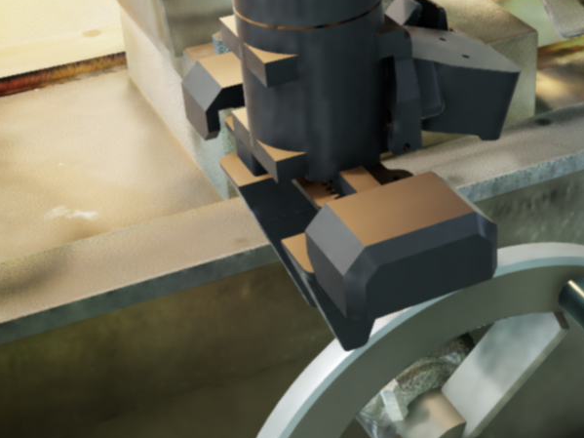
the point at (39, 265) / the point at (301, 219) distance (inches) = 5.9
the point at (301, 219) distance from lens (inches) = 21.1
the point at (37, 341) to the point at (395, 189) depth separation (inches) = 5.6
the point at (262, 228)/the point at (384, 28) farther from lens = point at (262, 228)
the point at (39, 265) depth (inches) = 24.1
